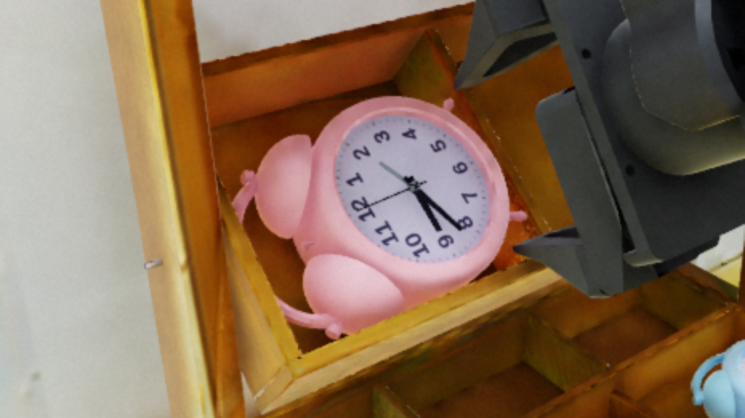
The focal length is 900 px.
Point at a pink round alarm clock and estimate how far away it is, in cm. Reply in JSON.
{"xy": [385, 218], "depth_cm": 37.3}
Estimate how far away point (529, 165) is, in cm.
46.6
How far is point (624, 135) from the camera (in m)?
0.29
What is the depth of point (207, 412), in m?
0.36
